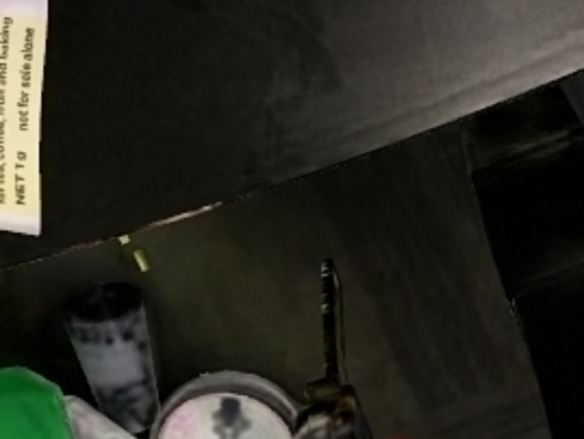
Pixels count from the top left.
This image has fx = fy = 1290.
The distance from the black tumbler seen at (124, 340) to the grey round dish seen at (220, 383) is 14.0cm.
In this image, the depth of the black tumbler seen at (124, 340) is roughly 134.8cm.
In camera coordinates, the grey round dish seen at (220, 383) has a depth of 143.5cm.
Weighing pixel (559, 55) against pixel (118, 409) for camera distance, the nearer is pixel (559, 55).
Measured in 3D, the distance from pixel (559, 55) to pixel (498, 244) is 45.8cm.
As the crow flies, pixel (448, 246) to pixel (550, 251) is 67.8cm.
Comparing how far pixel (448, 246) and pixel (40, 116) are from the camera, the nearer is pixel (40, 116).
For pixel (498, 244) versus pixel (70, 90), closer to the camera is pixel (70, 90).
